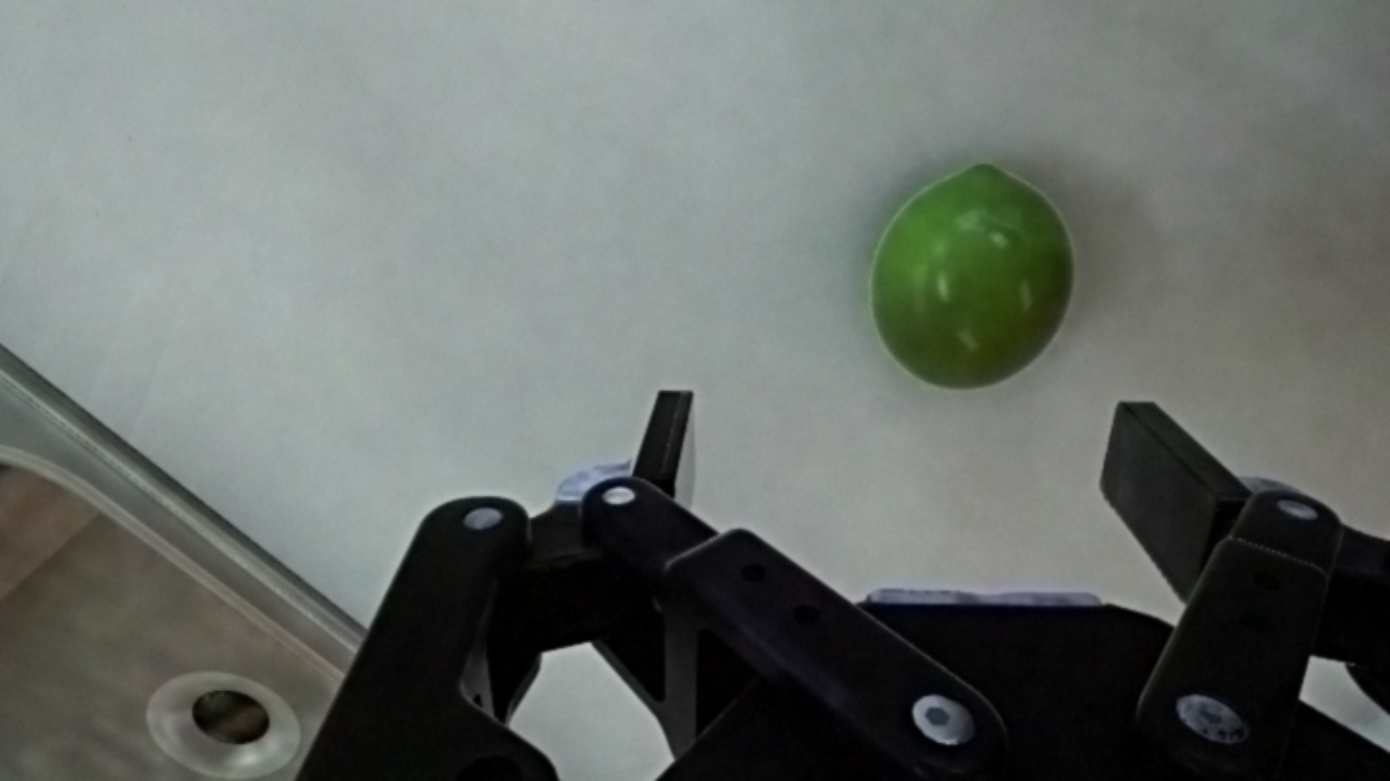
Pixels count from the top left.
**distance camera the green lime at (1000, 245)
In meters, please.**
0.201m

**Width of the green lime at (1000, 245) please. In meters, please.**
0.060m

